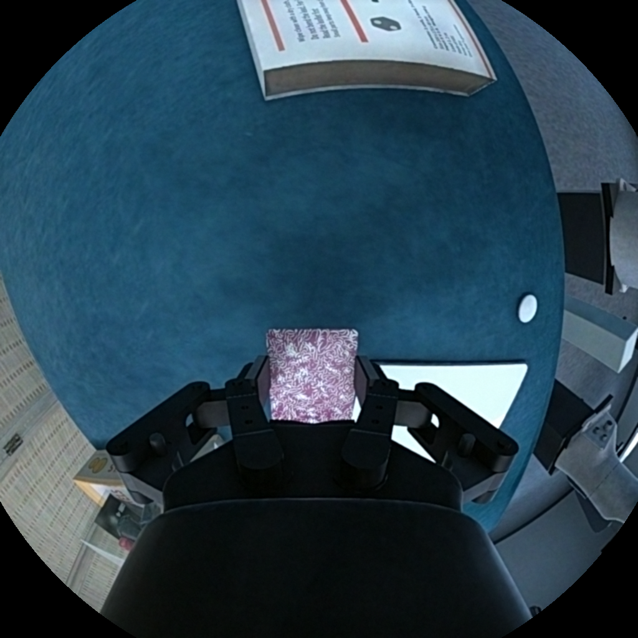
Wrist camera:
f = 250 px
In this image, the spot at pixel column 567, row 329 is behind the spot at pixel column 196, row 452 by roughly 12.1 in.
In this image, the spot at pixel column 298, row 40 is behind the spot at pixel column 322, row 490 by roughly 1.5 in.
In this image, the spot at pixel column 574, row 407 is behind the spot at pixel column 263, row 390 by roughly 9.4 in.
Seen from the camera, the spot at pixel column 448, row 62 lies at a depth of 3.7 in.
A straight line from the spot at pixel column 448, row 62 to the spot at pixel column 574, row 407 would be 28.9 in long.
